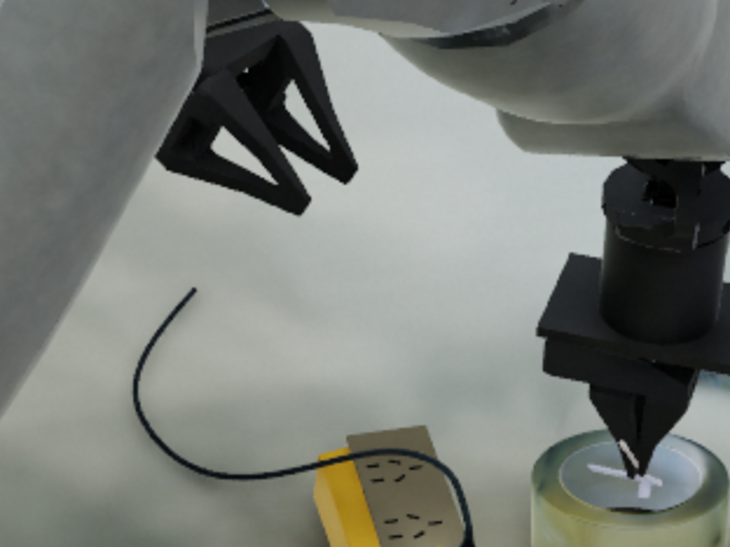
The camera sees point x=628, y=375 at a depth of 92.7 cm.
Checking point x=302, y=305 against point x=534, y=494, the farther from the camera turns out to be point x=302, y=305.
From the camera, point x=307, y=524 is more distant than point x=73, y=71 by 66.8 cm.
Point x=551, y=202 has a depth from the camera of 134.8 cm.
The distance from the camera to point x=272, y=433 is 114.6 cm.
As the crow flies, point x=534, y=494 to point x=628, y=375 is 12.9 cm.
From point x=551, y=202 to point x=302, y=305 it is 20.4 cm.
